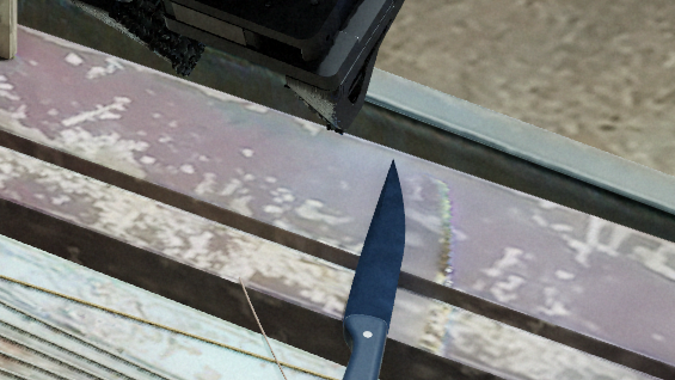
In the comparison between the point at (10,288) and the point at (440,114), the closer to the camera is the point at (10,288).
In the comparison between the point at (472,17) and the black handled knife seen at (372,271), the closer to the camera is the black handled knife seen at (372,271).
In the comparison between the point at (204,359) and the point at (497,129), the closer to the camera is the point at (204,359).
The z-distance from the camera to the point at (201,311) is 133 centimetres.
